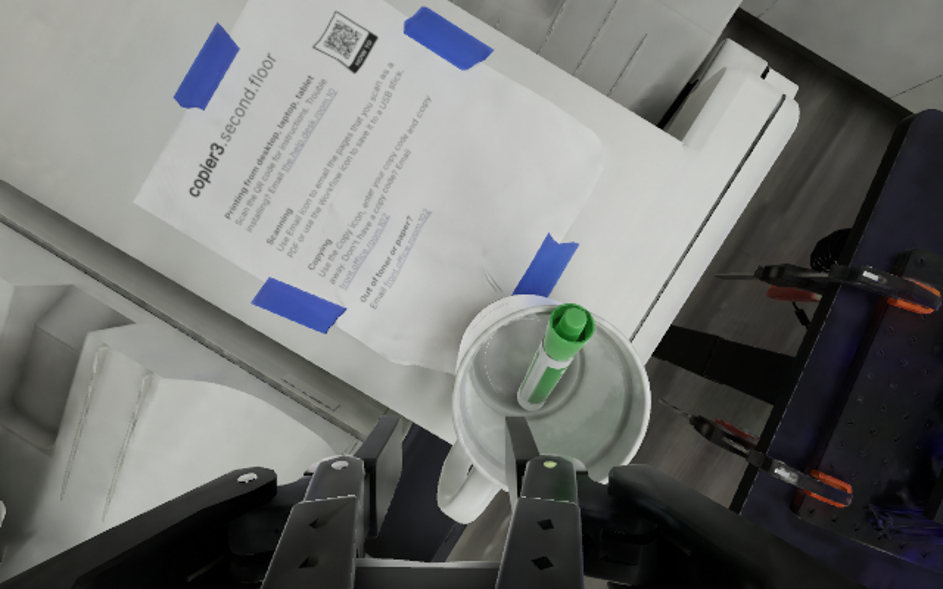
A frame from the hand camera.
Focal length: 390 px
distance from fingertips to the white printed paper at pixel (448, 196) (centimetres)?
roughly 18.7 cm
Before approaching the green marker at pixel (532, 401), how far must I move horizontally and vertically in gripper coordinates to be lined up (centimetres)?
4.3 cm to the right, 1.4 cm down
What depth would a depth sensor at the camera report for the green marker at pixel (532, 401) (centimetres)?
roughly 23.4 cm
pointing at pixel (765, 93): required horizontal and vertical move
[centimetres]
21.4 cm to the right, 19.1 cm up
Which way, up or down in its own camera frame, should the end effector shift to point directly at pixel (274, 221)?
up
